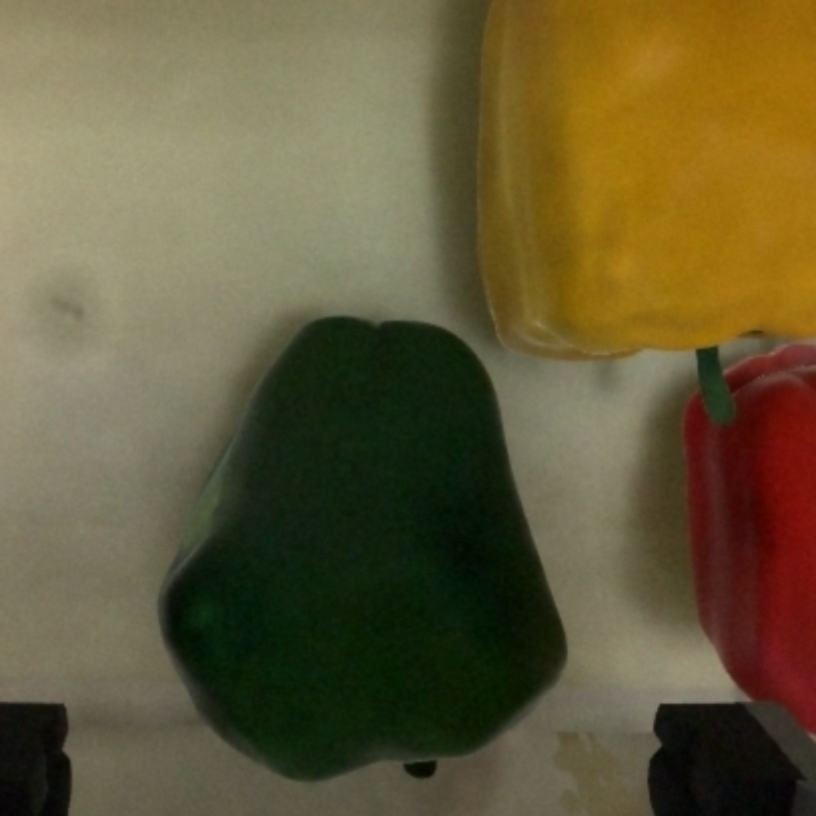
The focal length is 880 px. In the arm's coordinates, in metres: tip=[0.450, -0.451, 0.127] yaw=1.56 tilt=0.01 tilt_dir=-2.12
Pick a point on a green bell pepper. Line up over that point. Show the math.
Green bell pepper: pixel (313, 612)
Spot straight below the gripper: (342, 601)
Gap right in the image ~ -0.005 m
Gap up in the image ~ -0.002 m
Image right, in the arm's axes = (cos(yaw), sin(yaw)) = (cos(1.56), sin(1.56)) = (0.011, 1.000)
Image up, in the arm's axes = (-sin(yaw), cos(yaw)) = (-1.000, 0.011)
Move = gap right * image right + gap up * image up = -0.005 * (0.011, 1.000) + (-0.002) * (-1.000, 0.011) = (0.002, -0.005) m
New position = tip + move = (0.450, -0.451) + (0.002, -0.005) = (0.452, -0.456) m
Length of the move = sqrt(0.002**2 + (-0.005)**2) = 0.005 m
Lined up to begin with (within 0.02 m)? 0.005 < 0.02, so yes
